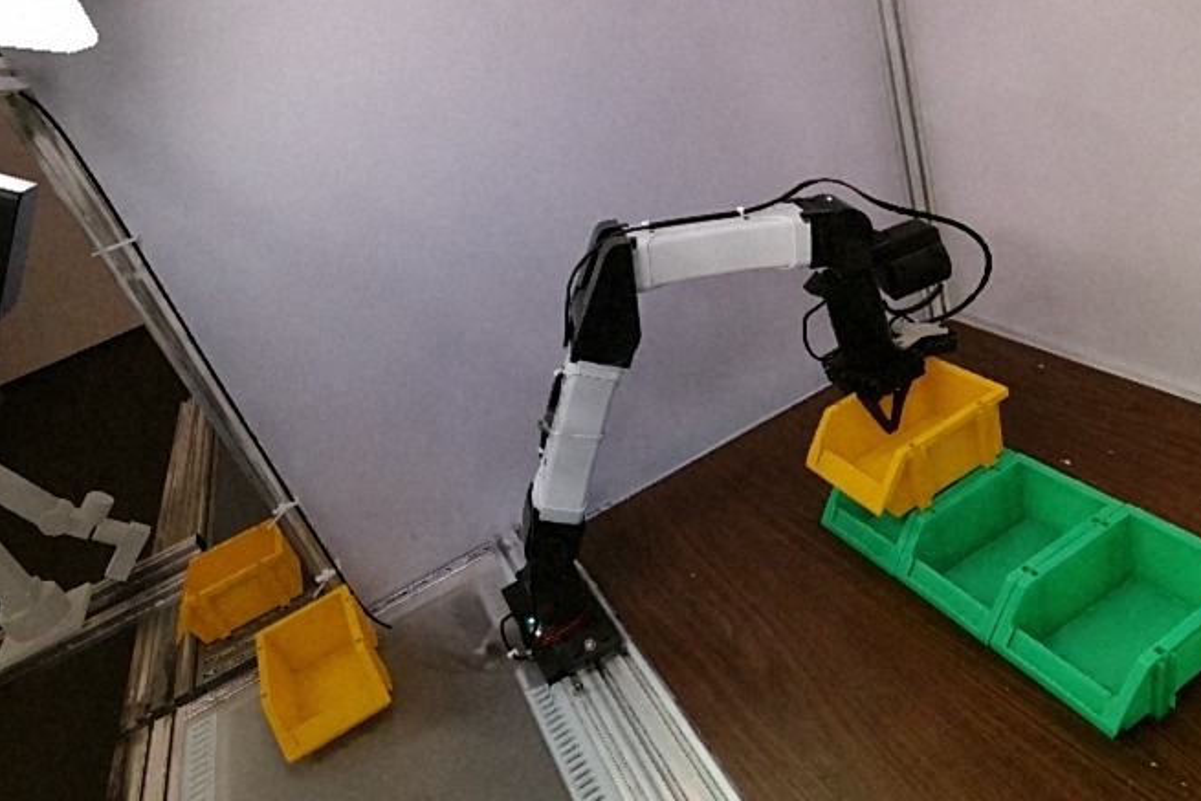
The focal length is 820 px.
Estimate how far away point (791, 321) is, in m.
1.279
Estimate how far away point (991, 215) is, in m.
1.188
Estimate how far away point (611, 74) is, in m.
1.050
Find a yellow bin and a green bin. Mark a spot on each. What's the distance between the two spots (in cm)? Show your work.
Yellow bin: at (937, 437), depth ≈ 81.4 cm
Green bin: at (1139, 583), depth ≈ 77.8 cm
Gap across the image ≈ 22.2 cm
Depth gap = 81.4 - 77.8 = 3.6 cm
Total distance = √(gap across the image² + depth gap²) = √(22.2² + 3.6²) = 22.5 cm
